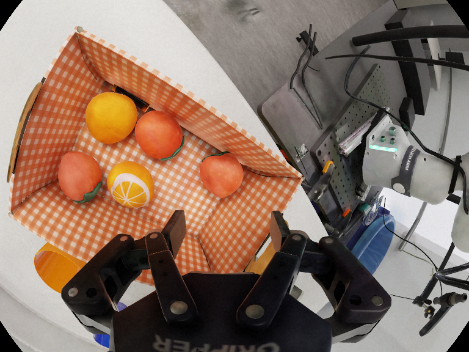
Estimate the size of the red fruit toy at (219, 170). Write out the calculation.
Real span ~ 4.9 cm
Edges: (212, 154), (231, 193)
Span in the image = sqrt((231 - 212)**2 + (193 - 154)**2) = 43 px
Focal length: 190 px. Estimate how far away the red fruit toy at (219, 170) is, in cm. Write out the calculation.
Distance from the camera = focal length * real span / span in the image = 190 * 4.9 / 43 = 21.7 cm
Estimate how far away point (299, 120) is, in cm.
37.1
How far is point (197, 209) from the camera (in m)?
0.254
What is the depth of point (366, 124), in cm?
43.3
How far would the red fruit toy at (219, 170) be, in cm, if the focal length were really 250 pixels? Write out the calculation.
Distance from the camera = focal length * real span / span in the image = 250 * 4.9 / 43 = 28.5 cm
